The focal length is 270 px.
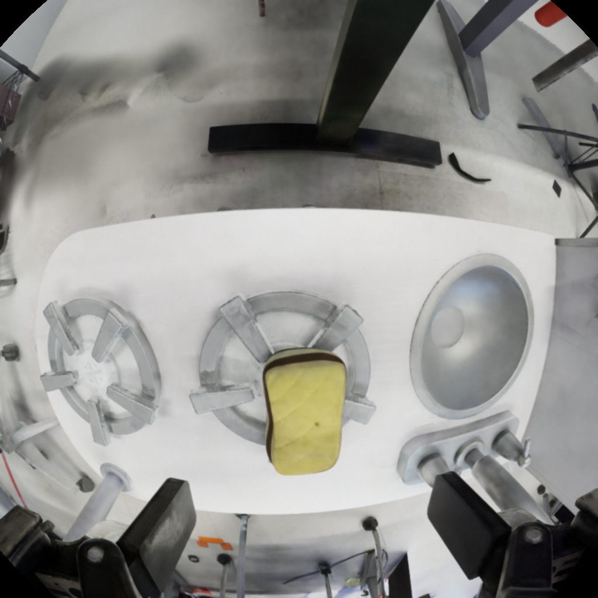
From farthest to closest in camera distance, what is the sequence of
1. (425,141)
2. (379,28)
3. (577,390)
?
(425,141), (379,28), (577,390)

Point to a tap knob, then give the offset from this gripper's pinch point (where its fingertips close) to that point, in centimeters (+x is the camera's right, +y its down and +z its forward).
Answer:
(504, 440), offset (21.7, 8.1, 11.7)

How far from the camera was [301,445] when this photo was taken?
13.9 cm

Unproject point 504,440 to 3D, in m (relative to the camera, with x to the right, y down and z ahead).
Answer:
(0.220, 0.152, 0.201)

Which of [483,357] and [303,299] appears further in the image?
[483,357]

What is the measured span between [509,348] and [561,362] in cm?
7.5

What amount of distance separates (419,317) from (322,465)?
0.439 feet

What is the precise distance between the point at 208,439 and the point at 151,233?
0.181 metres

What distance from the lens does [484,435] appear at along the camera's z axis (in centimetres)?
21.1

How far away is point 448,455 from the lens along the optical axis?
0.210 m

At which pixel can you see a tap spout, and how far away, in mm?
(497, 485), 103 mm

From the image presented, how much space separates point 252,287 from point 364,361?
9.9 cm

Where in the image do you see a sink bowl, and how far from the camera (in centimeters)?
(452, 379), 25.9 centimeters

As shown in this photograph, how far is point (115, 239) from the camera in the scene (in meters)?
0.181

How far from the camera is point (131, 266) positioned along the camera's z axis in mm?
185

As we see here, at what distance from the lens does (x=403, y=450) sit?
0.217m

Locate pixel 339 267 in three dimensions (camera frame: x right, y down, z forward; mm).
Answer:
(30, -23, 195)

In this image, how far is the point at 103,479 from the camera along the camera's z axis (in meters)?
0.192

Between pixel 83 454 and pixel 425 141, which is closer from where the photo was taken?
pixel 83 454

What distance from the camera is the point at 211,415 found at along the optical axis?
0.673 feet

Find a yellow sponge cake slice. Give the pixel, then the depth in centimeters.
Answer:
(313,414), 13.8 centimeters
